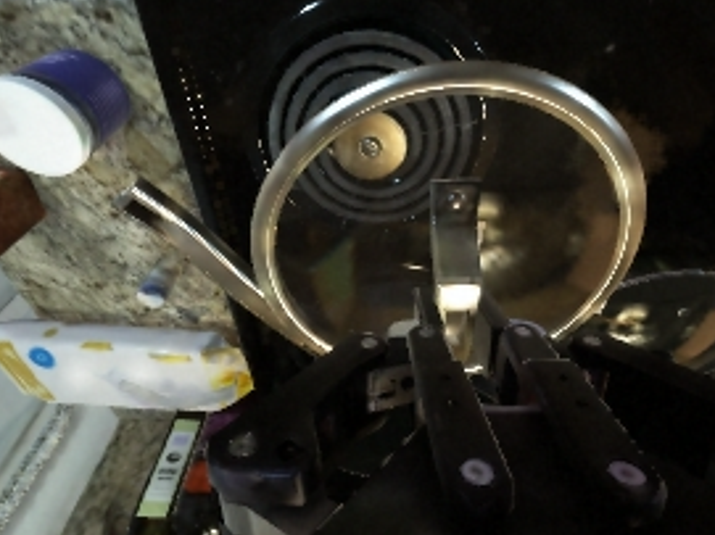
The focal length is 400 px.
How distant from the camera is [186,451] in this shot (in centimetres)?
56.5

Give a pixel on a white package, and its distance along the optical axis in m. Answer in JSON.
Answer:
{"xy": [51, 351], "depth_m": 0.484}

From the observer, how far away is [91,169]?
385mm

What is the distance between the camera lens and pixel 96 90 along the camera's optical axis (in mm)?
299

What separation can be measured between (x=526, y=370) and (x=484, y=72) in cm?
9.6

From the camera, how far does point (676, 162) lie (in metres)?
0.30

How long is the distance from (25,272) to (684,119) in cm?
65.9

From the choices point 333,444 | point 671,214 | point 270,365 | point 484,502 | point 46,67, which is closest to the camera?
point 484,502

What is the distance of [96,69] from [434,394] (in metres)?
0.35

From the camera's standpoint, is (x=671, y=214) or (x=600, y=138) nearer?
(x=600, y=138)

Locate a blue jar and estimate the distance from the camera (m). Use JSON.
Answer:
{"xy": [67, 69], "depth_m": 0.289}

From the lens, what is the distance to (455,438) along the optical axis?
0.07m

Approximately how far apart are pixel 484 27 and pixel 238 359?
16.94 inches

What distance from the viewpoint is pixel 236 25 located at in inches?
10.00

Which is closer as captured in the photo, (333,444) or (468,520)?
(468,520)

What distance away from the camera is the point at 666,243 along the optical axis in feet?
1.14

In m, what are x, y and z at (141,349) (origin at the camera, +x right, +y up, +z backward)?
(-0.256, -0.100, -0.483)

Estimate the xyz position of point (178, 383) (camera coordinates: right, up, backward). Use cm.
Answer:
(-22.7, -15.2, -51.5)

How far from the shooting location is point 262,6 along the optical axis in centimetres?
24.7
